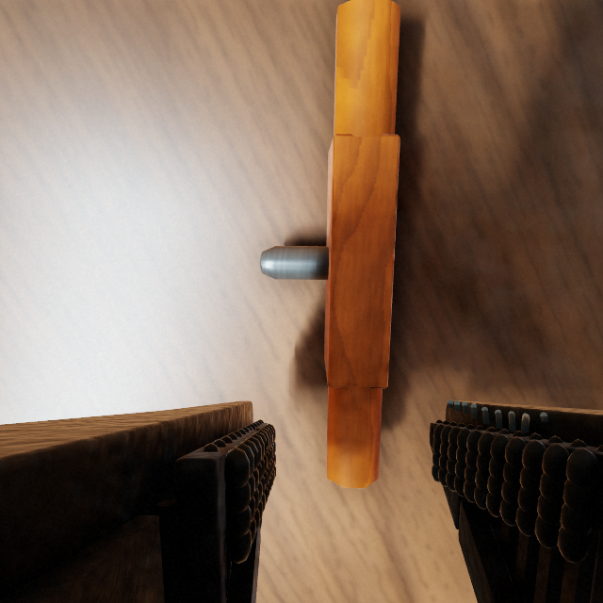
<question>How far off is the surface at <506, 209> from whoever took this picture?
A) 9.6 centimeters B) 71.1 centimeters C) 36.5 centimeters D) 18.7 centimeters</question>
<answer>A) 9.6 centimeters</answer>
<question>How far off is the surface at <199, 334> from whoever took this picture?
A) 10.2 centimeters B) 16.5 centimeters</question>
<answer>A) 10.2 centimeters</answer>
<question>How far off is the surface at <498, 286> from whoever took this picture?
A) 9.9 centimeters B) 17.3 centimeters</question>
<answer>A) 9.9 centimeters</answer>
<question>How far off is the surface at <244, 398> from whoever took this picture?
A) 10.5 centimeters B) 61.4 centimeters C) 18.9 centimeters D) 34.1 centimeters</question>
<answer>A) 10.5 centimeters</answer>
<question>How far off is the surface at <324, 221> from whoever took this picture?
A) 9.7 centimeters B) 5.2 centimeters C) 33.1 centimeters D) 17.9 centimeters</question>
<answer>A) 9.7 centimeters</answer>
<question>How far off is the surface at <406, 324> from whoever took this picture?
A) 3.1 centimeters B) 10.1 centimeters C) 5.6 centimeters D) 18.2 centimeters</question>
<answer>B) 10.1 centimeters</answer>
